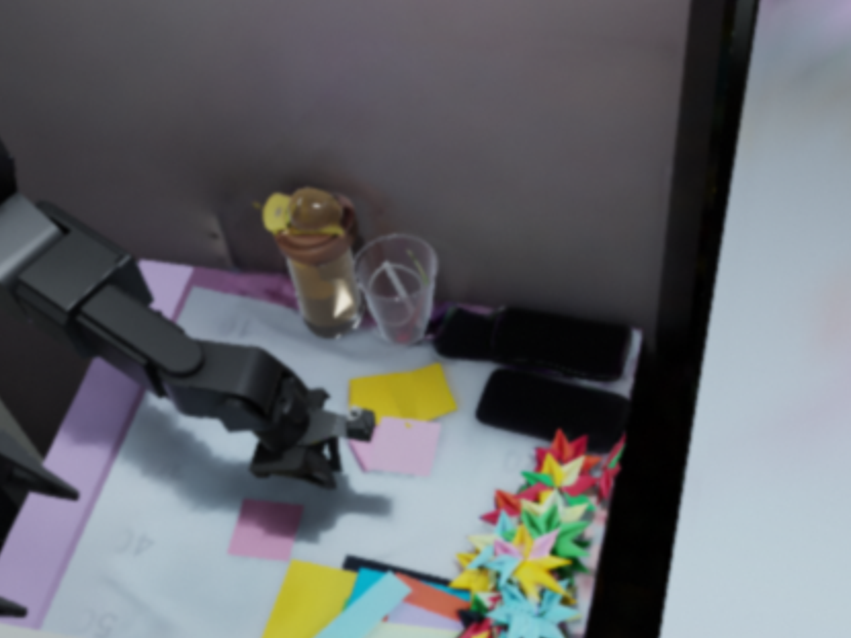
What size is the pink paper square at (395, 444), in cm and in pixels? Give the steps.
Actual span: about 7.1 cm
Edge pixels: (375, 441), (434, 450)
Apparent span = sqrt((434 - 375)^2 + (450 - 441)^2) = 60 px
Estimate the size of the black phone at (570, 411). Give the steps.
Actual span: about 17.5 cm
Edge pixels: (484, 390), (624, 425)
Apparent span = sqrt((624 - 484)^2 + (425 - 390)^2) = 144 px
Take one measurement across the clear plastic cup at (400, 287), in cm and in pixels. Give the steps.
Actual span: about 9.1 cm
Edge pixels: (369, 303), (438, 269)
Apparent span = sqrt((438 - 369)^2 + (303 - 269)^2) = 77 px
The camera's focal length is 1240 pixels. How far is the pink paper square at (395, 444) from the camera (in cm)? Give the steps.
Depth = focal length * actual span / apparent span = 1240 * 7.1 / 60 = 146.7 cm
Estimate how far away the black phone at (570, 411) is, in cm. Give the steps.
Depth = focal length * actual span / apparent span = 1240 * 17.5 / 144 = 150.7 cm
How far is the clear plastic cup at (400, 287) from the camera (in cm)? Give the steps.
Depth = focal length * actual span / apparent span = 1240 * 9.1 / 77 = 146.5 cm
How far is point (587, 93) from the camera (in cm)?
123.2
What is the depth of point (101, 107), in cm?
139.8
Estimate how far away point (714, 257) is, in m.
2.549
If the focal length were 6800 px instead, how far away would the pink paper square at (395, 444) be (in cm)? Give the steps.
Depth = focal length * actual span / apparent span = 6800 * 7.1 / 60 = 804.7 cm
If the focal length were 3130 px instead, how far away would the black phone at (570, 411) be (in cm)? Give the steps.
Depth = focal length * actual span / apparent span = 3130 * 17.5 / 144 = 380.4 cm
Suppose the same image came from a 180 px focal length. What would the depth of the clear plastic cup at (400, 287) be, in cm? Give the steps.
Depth = focal length * actual span / apparent span = 180 * 9.1 / 77 = 21.3 cm
